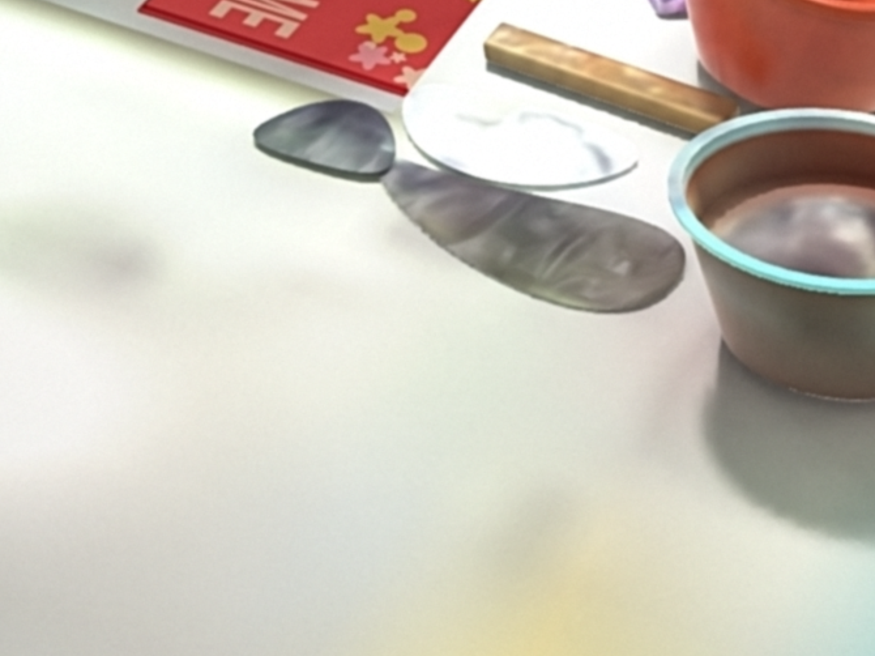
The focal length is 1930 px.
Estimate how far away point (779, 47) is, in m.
1.262
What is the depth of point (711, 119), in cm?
127.8
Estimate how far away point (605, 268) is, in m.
1.187
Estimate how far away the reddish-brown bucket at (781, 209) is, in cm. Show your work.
Actual size ≈ 16.9 cm
Edge pixels: (769, 380), (869, 115)
Apparent size = √((869 − 769)² + (380 − 115)²) = 283 px
Depth = focal length × actual size / apparent size = 1930 × 16.9 / 283 = 115.3 cm
